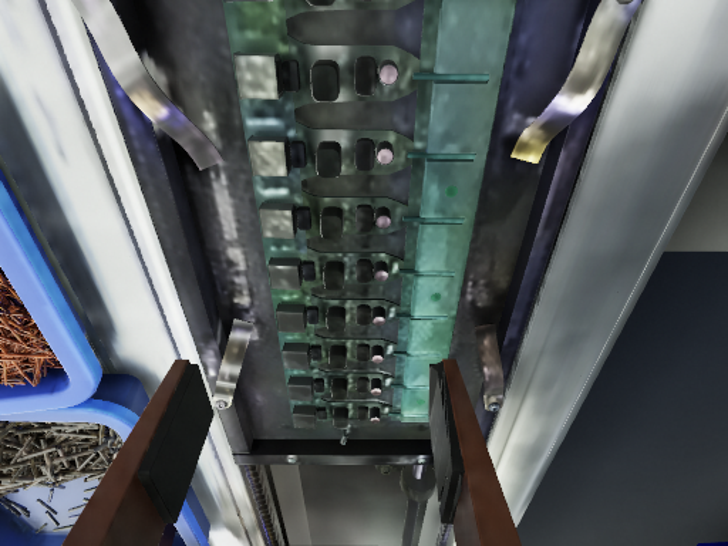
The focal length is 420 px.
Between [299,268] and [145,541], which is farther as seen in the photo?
[299,268]

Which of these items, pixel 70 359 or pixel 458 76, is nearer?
pixel 458 76

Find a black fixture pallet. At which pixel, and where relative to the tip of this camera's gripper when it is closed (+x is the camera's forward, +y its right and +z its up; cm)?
(542, 90), offset (1.6, 8.0, 10.5)

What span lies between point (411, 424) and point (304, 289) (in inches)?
5.26

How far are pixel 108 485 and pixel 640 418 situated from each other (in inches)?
77.44

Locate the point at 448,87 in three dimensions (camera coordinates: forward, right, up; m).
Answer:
(0.147, 0.030, 0.066)

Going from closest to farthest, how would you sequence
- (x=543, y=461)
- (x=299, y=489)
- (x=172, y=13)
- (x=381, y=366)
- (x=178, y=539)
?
1. (x=172, y=13)
2. (x=381, y=366)
3. (x=543, y=461)
4. (x=178, y=539)
5. (x=299, y=489)

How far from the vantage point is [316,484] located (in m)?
0.558

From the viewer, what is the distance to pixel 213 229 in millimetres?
187

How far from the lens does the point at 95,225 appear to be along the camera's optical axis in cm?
18.1

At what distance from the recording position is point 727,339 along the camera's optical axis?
135.0 cm

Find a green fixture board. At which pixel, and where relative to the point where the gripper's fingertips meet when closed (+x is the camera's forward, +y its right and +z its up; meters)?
(259,66), offset (0.003, -0.020, 0.107)

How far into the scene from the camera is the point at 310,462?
286 millimetres

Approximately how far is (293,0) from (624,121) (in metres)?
0.124

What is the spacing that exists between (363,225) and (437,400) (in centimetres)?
8.5

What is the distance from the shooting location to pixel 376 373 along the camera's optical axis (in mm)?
245

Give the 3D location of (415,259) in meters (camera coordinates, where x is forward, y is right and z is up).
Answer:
(0.193, 0.024, 0.006)

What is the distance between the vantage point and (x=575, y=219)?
17.6 centimetres

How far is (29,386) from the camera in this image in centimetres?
19.9
